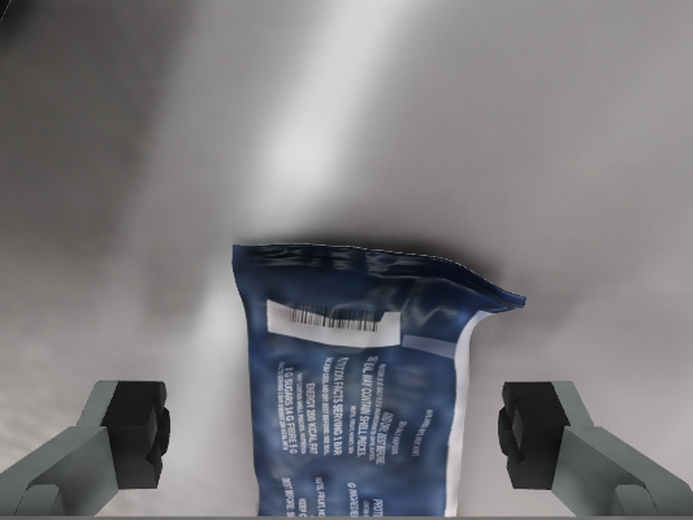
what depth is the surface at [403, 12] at The camera is 15.0 cm from the surface at [403, 12].
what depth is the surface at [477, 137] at The camera is 16.3 cm from the surface at [477, 137].
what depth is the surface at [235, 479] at The camera is 21.1 cm from the surface at [235, 479].
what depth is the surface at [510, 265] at The camera is 17.8 cm from the surface at [510, 265].
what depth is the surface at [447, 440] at The camera is 18.6 cm from the surface at [447, 440].
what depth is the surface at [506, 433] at The camera is 16.3 cm from the surface at [506, 433].
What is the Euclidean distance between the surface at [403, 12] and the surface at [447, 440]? Just about 10.4 cm.
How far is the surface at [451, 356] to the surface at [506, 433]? Just about 2.2 cm.
